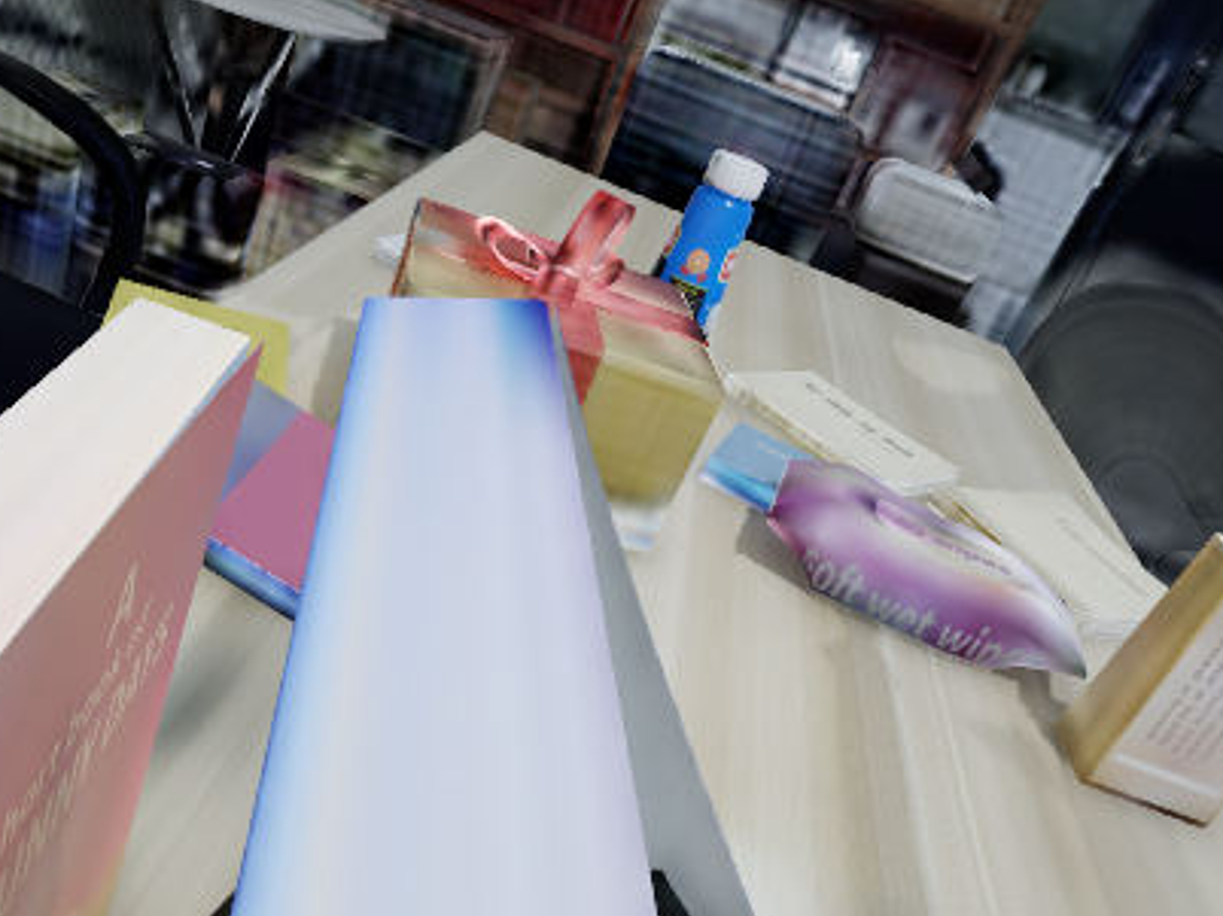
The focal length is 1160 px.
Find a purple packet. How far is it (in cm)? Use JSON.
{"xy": [813, 500], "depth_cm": 77.6}
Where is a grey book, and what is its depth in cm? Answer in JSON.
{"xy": [491, 716], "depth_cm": 9.3}
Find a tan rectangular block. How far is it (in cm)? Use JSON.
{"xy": [1200, 655], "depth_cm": 65.4}
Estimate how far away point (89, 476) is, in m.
0.218
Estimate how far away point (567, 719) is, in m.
0.093
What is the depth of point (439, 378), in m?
0.151
